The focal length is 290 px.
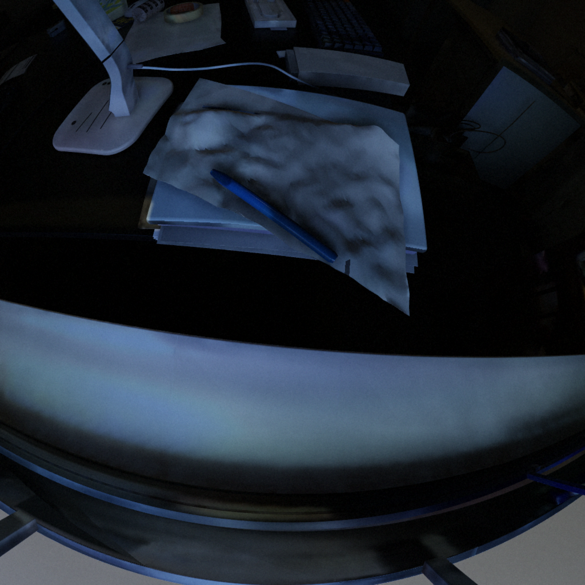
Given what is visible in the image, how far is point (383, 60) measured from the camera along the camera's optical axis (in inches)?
15.04

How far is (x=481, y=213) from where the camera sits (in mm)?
1273

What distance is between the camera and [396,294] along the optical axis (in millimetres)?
251

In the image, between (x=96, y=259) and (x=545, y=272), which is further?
(x=96, y=259)

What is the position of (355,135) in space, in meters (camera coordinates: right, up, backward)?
(0.070, 0.176, -0.280)

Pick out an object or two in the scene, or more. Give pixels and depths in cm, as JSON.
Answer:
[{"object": "pale tape roll", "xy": [170, 12], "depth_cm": 39.7}, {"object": "white desk lamp", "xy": [112, 100], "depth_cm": 27.7}, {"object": "white paper sheet", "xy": [157, 43], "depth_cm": 37.4}]

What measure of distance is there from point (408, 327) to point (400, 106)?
3.020ft

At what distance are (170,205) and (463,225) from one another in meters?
1.404

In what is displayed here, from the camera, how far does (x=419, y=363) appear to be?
24.9 cm

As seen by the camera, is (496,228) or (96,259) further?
(496,228)

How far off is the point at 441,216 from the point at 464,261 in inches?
9.51

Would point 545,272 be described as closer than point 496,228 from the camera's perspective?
Yes

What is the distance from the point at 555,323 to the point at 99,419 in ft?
3.071

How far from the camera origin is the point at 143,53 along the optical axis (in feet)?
1.189

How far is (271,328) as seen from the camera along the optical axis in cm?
100.7

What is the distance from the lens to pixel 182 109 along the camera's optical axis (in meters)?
0.280

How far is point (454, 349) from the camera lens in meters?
0.984

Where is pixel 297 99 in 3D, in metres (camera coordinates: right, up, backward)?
(0.007, 0.244, -0.304)
